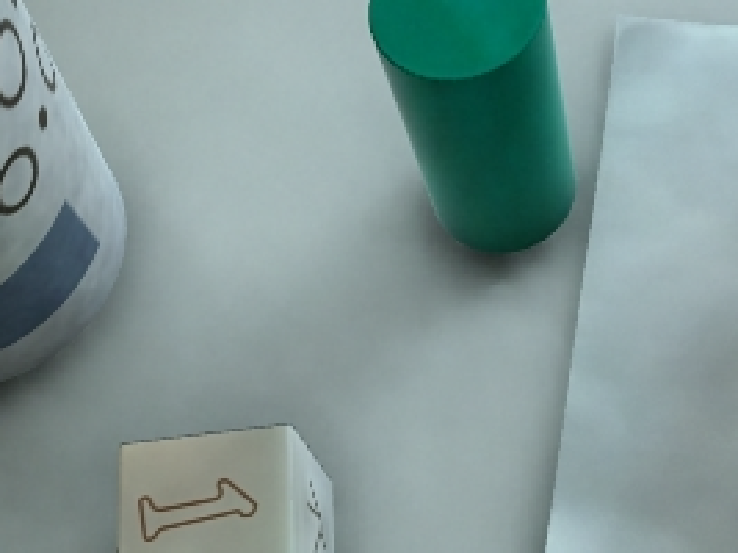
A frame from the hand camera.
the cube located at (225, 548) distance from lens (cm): 23.6
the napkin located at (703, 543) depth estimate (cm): 24.6
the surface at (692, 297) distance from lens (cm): 26.8
